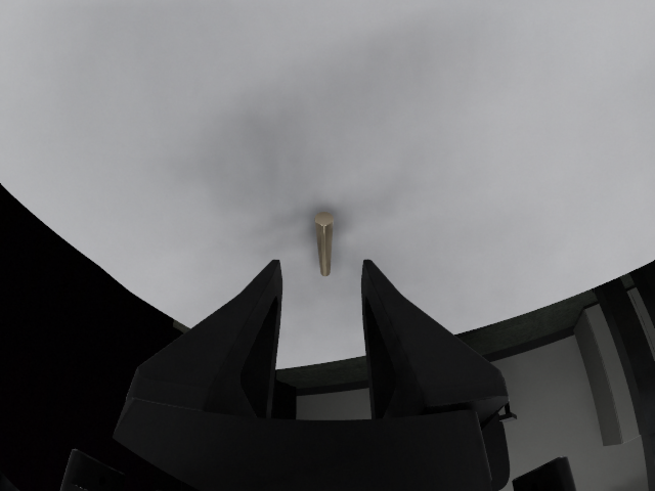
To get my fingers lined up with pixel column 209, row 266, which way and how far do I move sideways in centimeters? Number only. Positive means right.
-6.2
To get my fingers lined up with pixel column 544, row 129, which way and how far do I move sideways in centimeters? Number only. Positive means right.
8.6
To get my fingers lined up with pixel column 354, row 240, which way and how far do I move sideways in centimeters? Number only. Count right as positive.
1.5
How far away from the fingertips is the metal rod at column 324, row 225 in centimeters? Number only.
1.9
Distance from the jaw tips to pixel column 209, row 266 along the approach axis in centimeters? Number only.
2.7
